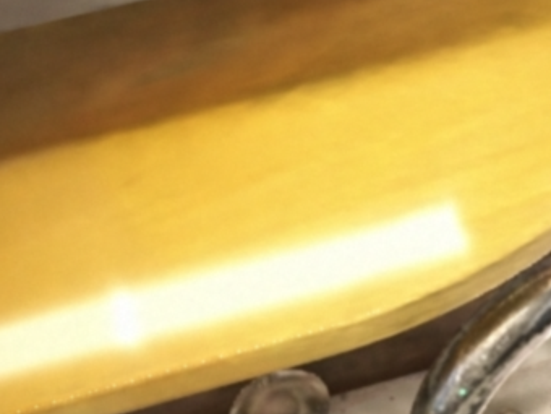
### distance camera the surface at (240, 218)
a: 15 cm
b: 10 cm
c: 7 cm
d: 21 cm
d

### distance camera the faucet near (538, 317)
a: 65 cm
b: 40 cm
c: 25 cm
c

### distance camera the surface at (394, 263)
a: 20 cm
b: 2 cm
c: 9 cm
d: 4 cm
a

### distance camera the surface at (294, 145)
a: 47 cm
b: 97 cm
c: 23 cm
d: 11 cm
c

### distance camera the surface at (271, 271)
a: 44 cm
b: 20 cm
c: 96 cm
b

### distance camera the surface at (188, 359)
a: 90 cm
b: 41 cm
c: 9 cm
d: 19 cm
d

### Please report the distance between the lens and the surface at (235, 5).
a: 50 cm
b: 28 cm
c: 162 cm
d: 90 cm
b

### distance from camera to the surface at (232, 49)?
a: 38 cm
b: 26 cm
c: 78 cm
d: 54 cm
b

